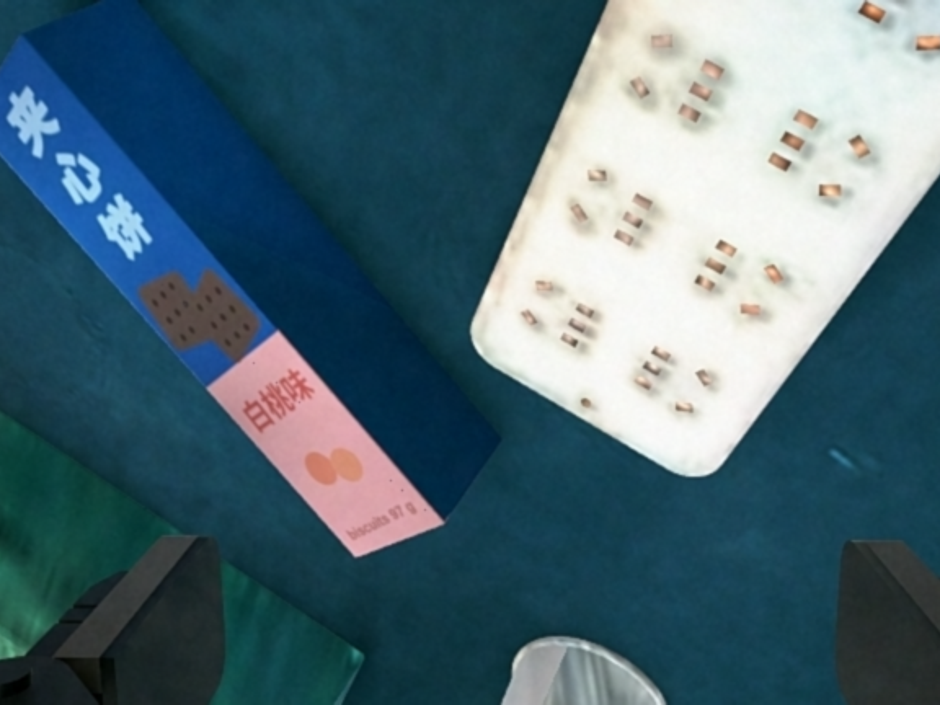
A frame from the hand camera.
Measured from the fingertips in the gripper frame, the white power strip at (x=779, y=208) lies 6.6 cm right, 4.5 cm up and 13.7 cm forward.
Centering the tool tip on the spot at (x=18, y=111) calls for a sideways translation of 16.9 cm left.
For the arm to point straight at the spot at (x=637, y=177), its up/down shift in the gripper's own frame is 5.2 cm up.
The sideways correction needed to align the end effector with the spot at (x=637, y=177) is 3.0 cm right.
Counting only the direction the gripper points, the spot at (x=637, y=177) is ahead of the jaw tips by 15.0 cm.
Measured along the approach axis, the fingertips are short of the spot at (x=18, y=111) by 20.8 cm.
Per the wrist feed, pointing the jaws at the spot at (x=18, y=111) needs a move up.
